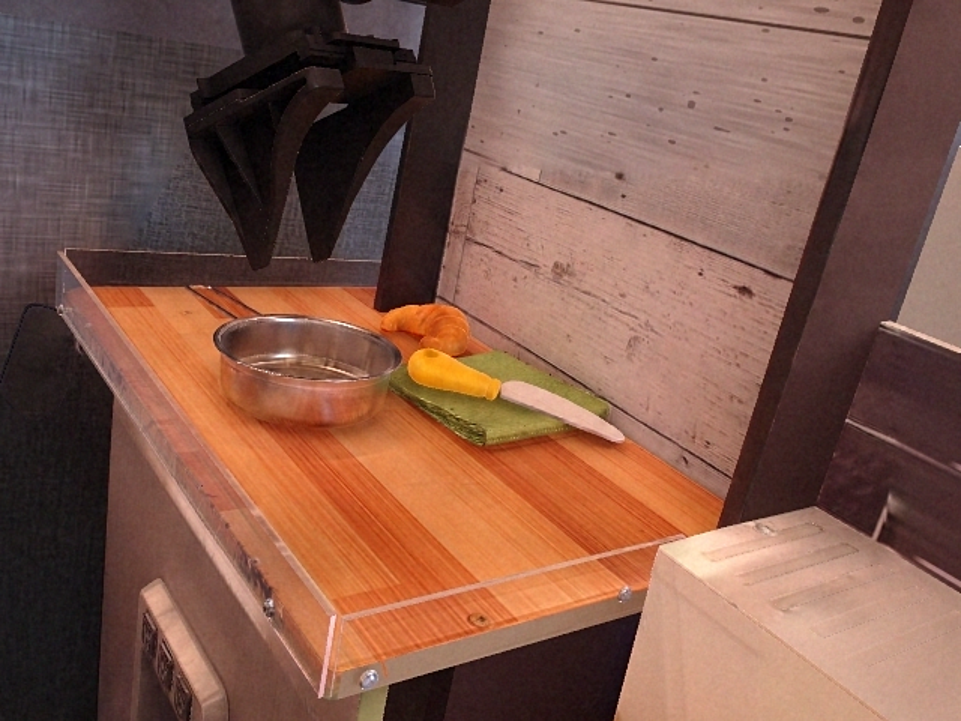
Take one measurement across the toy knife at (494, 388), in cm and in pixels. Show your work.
Physical span ≈ 12.4 cm
Edges: (408, 360), (618, 430)
Span in pixels = √((618 - 408)² + (430 - 360)²) = 221 px
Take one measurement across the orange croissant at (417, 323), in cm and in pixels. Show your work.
Physical span ≈ 6.0 cm
Edges: (386, 315), (469, 336)
Span in pixels = √((469 - 386)² + (336 - 315)²) = 86 px
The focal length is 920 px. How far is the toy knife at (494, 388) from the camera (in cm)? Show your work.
Depth = focal length · physical span / span in pixels = 920 · 12.4 / 221 = 51.6 cm
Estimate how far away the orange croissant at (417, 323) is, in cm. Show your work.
Depth = focal length · physical span / span in pixels = 920 · 6.0 / 86 = 64.2 cm
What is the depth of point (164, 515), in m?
0.507
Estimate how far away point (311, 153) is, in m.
0.536
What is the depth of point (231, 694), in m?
0.435
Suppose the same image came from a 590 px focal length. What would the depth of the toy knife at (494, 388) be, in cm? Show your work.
Depth = focal length · physical span / span in pixels = 590 · 12.4 / 221 = 33.1 cm
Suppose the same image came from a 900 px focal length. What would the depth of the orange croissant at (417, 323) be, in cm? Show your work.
Depth = focal length · physical span / span in pixels = 900 · 6.0 / 86 = 62.8 cm
